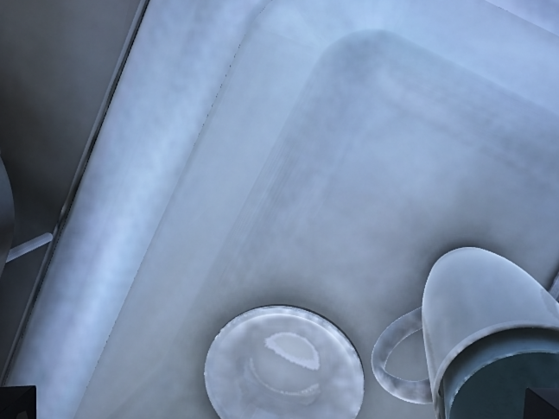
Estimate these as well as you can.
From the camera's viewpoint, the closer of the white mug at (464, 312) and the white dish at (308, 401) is the white mug.
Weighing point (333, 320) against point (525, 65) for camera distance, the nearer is point (525, 65).
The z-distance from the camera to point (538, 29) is 184 millimeters.
